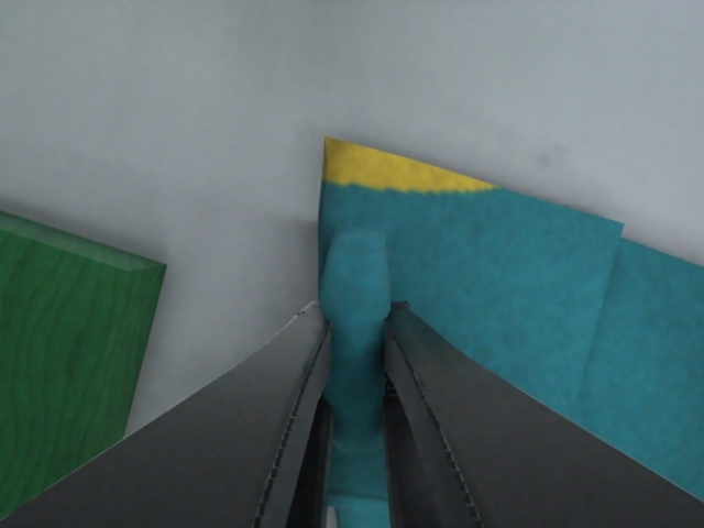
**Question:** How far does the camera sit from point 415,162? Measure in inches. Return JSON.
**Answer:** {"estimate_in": 4}

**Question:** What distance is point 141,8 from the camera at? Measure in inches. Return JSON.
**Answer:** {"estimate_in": 5}

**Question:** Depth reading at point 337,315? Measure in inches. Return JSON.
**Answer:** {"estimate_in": 3}

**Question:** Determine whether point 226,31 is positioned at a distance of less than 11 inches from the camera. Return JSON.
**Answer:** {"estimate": true}

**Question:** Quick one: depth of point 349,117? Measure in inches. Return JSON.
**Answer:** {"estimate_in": 5}

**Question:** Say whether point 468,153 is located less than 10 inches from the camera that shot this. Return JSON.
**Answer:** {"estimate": true}

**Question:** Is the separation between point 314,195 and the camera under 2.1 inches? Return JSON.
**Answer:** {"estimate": false}

